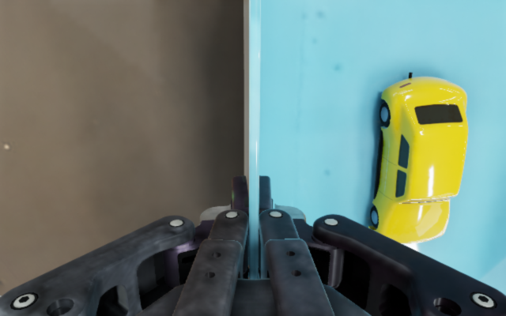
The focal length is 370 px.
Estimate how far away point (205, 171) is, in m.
0.29
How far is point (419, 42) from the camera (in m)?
0.21
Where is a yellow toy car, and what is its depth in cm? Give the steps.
Position in the image: (402, 169)
Endpoints: (412, 244), (428, 76)
Span in the image = sqrt((428 - 412)**2 + (244 - 76)**2) = 169 px
Actual span ~ 10.3 cm
Distance = focal length * actual span / span in the image = 370 * 10.3 / 169 = 22.6 cm
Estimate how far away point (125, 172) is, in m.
0.28
